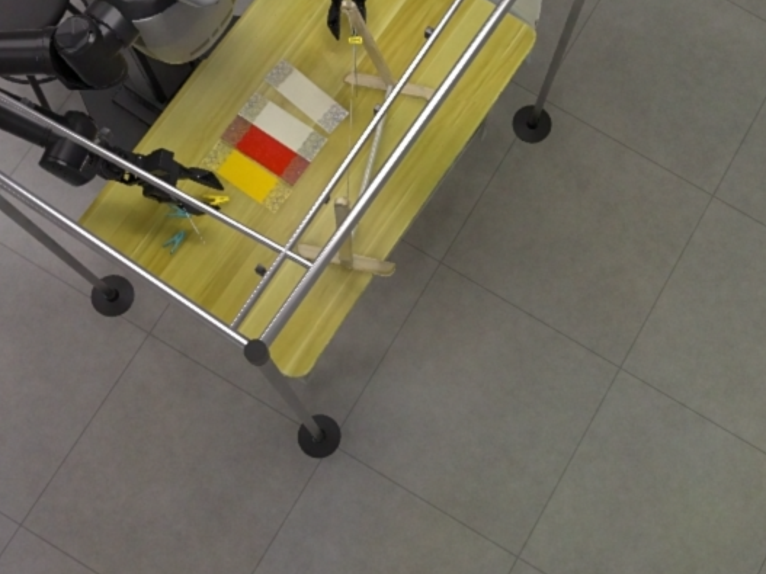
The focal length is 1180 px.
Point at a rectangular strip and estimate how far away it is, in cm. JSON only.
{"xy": [323, 115], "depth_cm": 274.9}
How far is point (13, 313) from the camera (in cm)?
330.4
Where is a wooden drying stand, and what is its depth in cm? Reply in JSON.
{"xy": [388, 85], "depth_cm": 275.9}
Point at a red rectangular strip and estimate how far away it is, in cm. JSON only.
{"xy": [272, 157], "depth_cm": 271.3}
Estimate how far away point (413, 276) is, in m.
3.414
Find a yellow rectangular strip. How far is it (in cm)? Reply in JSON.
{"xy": [239, 169], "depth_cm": 270.0}
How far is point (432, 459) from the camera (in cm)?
327.6
